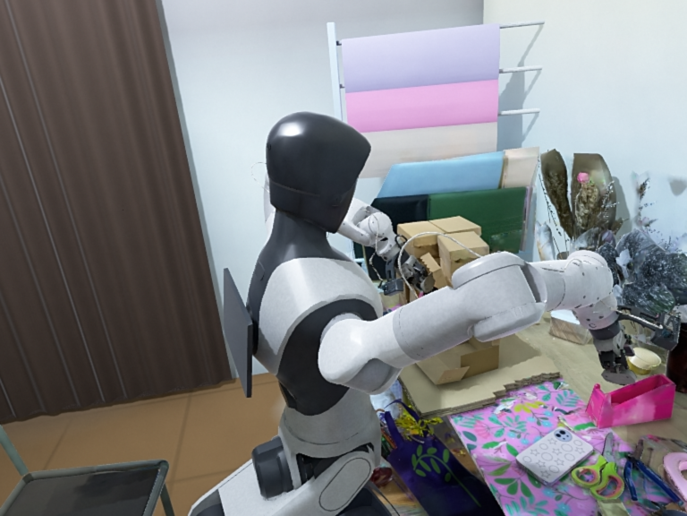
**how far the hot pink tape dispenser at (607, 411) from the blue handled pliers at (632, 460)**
about 4.2 inches

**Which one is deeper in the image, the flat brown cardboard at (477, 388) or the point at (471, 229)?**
the point at (471, 229)

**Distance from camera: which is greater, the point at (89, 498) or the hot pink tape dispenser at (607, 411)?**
the point at (89, 498)

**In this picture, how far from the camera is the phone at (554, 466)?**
about 37.6 inches

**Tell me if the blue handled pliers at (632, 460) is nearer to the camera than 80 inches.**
yes

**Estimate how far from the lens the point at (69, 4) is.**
about 76.5 inches

